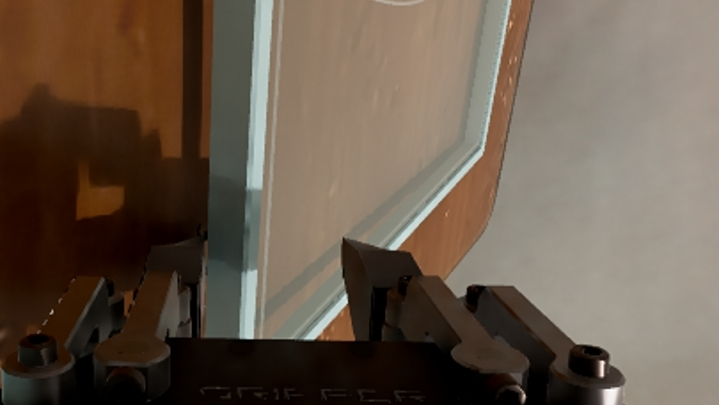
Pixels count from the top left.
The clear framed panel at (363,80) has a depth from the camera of 26.0 cm.
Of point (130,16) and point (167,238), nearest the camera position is point (130,16).
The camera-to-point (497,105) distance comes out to 48.4 cm.
